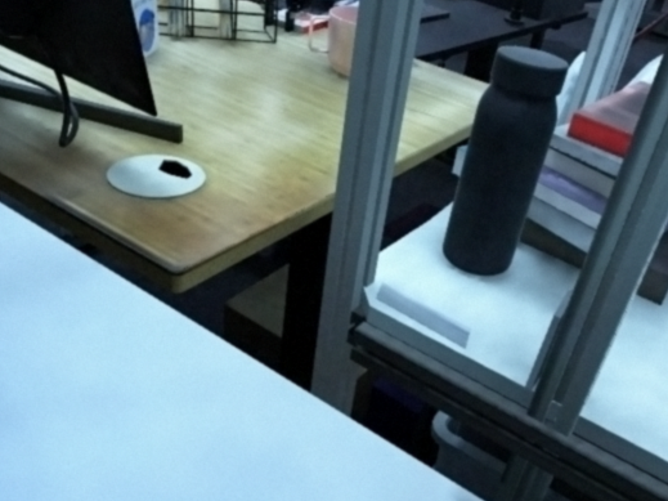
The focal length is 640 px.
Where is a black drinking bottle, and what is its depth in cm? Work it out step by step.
Pixel: (480, 219)
Edge pixels: (467, 272), (537, 50)
Apparent size = √((537 - 467)² + (272 - 50)²) = 233 px
Physical size ≈ 23.1 cm
Depth = focal length · physical size / apparent size = 640 · 23.1 / 233 = 63.5 cm
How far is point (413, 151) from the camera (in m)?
0.817
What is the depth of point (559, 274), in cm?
72.4
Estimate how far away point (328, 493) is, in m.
0.279
